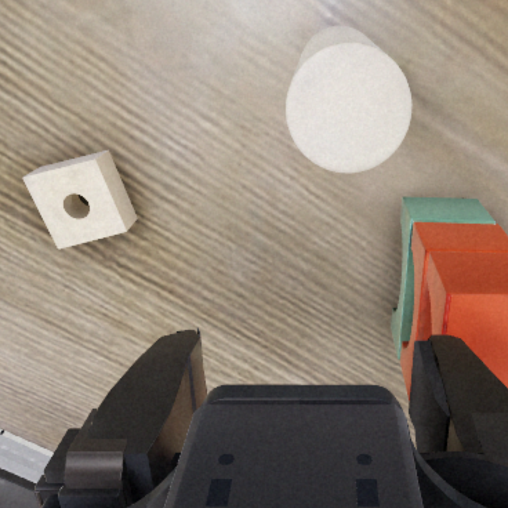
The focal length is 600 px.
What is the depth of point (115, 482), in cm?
10.1
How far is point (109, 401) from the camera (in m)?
0.114
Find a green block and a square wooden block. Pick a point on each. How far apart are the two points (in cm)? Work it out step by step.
Green block: pixel (405, 314), depth ≈ 23.0 cm
Square wooden block: pixel (65, 178), depth ≈ 21.9 cm
Difference across the image ≈ 13.5 cm
Depth difference = 23.0 - 21.9 = 1.1 cm
Distance = √(difference across the image² + depth difference²) = √(13.5² + 1.1²) = 13.5 cm
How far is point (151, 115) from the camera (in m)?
0.223
